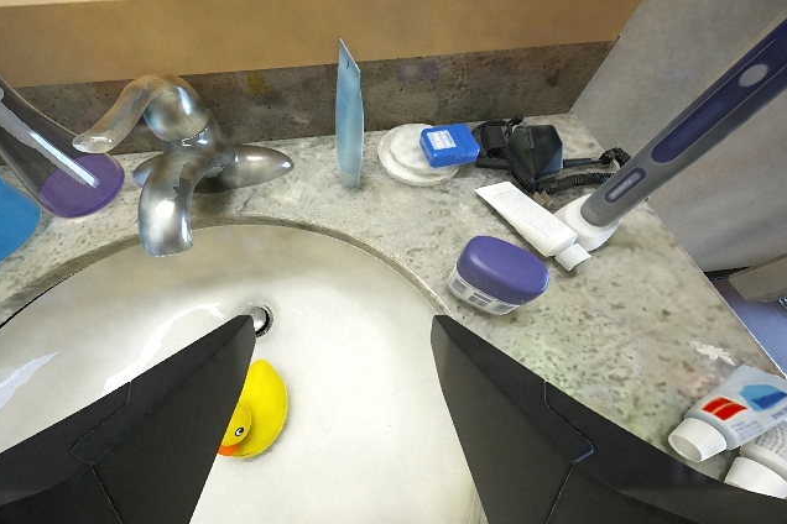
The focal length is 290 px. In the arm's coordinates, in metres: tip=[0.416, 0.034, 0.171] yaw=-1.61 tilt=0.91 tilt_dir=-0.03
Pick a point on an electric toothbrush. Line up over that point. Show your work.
Electric toothbrush: at (766, 66)
Where the gripper would land: (351, 393)
Error right in the image ~ 0.209 m
Error up in the image ~ 0.127 m
Image right, in the arm's axes = (cos(yaw), sin(yaw)) = (cos(-1.61), sin(-1.61)) = (-0.039, -0.999)
Image up, in the arm's axes = (-sin(yaw), cos(yaw)) = (0.999, -0.039)
Move = error right * image right + error up * image up = 0.209 * (-0.039, -0.999) + 0.127 * (0.999, -0.039) = (0.119, -0.214) m
Target = tip + move = (0.416, 0.034) + (0.119, -0.214) = (0.535, -0.180) m
Length of the move = sqrt(0.119**2 + (-0.214)**2) = 0.245 m
Lined up before the move (within 0.02 m)? 0.245 >= 0.02, so no
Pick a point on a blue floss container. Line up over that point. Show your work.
Blue floss container: at (434, 145)
Where the gripper would land: (351, 393)
Error right in the image ~ 0.085 m
Error up in the image ~ 0.211 m
Image right, in the arm's axes = (cos(yaw), sin(yaw)) = (cos(-1.61), sin(-1.61)) = (-0.039, -0.999)
Image up, in the arm's axes = (-sin(yaw), cos(yaw)) = (0.999, -0.039)
Move = error right * image right + error up * image up = 0.085 * (-0.039, -0.999) + 0.211 * (0.999, -0.039) = (0.207, -0.093) m
Target = tip + move = (0.416, 0.034) + (0.207, -0.093) = (0.623, -0.059) m
Length of the move = sqrt(0.207**2 + (-0.093)**2) = 0.227 m
Lined up before the move (within 0.02 m)? 0.227 >= 0.02, so no
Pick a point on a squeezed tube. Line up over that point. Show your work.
Squeezed tube: at (749, 391)
Where the gripper would land: (351, 393)
Error right in the image ~ 0.268 m
Error up in the image ~ -0.009 m
Image right, in the arm's axes = (cos(yaw), sin(yaw)) = (cos(-1.61), sin(-1.61)) = (-0.039, -0.999)
Image up, in the arm's axes = (-sin(yaw), cos(yaw)) = (0.999, -0.039)
Move = error right * image right + error up * image up = 0.268 * (-0.039, -0.999) + (-0.009) * (0.999, -0.039) = (-0.019, -0.267) m
Target = tip + move = (0.416, 0.034) + (-0.019, -0.267) = (0.397, -0.233) m
Length of the move = sqrt((-0.019)**2 + (-0.267)**2) = 0.268 m
Lined up before the move (within 0.02 m)? 0.268 >= 0.02, so no
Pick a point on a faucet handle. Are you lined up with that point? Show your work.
Faucet handle: at (178, 101)
Where the gripper would land: (351, 393)
Error right in the image ~ -0.131 m
Error up in the image ~ 0.190 m
Image right, in the arm's axes = (cos(yaw), sin(yaw)) = (cos(-1.61), sin(-1.61)) = (-0.039, -0.999)
Image up, in the arm's axes = (-sin(yaw), cos(yaw)) = (0.999, -0.039)
Move = error right * image right + error up * image up = -0.131 * (-0.039, -0.999) + 0.190 * (0.999, -0.039) = (0.195, 0.123) m
Target = tip + move = (0.416, 0.034) + (0.195, 0.123) = (0.611, 0.157) m
Length of the move = sqrt(0.195**2 + 0.123**2) = 0.231 m
Lined up (within 0.02 m)? 0.231 >= 0.02, so no
